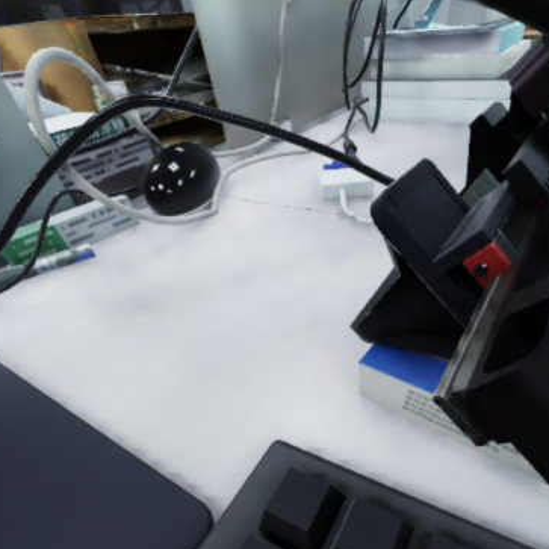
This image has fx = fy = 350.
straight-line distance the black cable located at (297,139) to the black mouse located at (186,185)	5 in
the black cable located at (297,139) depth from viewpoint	9 in
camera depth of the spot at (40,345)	8 in
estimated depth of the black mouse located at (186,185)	13 in
